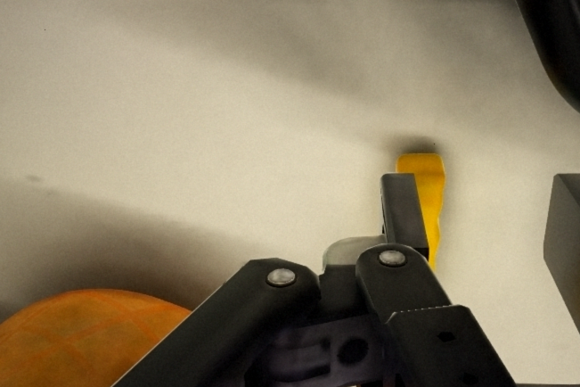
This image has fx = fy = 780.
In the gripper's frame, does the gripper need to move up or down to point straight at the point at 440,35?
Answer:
up
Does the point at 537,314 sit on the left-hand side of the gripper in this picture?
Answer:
No
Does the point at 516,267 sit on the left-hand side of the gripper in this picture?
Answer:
No
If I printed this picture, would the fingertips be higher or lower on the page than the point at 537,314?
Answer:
Higher
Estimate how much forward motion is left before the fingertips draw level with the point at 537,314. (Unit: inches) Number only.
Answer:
1.5
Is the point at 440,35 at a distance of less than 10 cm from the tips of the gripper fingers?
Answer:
Yes
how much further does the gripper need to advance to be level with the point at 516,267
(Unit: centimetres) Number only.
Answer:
3.4
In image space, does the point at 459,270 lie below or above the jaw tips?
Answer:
Below
